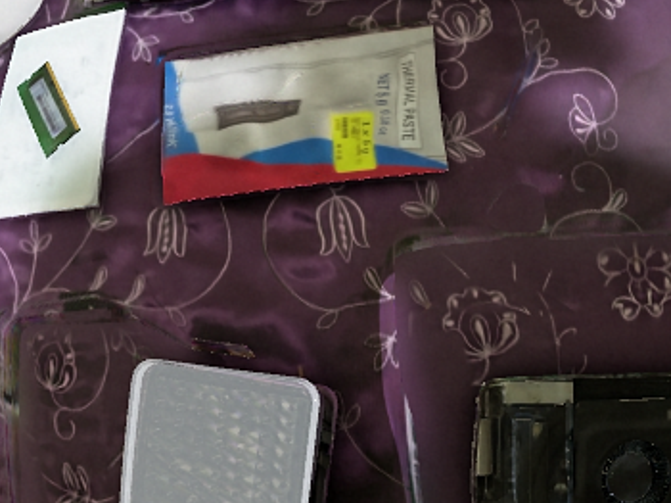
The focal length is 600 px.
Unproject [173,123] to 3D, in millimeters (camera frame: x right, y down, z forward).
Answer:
(-98, -76, 349)

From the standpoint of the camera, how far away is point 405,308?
0.318m

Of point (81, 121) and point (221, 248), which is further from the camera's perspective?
point (81, 121)

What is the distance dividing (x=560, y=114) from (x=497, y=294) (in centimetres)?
11.4

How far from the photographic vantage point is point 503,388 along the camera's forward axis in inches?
11.40

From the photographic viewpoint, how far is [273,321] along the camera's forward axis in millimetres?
327

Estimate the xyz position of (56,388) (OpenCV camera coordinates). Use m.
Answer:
(-0.174, 0.081, 0.340)

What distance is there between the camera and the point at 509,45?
1.122 ft

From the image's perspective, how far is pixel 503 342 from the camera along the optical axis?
0.306 meters

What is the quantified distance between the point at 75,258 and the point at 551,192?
28.6 cm

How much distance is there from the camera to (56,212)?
0.365 metres

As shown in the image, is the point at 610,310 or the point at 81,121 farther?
the point at 81,121

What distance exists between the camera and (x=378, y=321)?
31.9 cm

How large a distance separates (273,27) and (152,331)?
20.0 cm

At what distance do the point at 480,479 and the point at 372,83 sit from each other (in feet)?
0.732

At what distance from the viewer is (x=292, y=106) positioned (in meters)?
0.335

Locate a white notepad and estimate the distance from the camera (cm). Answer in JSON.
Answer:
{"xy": [79, 185], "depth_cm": 36.0}

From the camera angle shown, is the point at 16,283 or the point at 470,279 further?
the point at 16,283
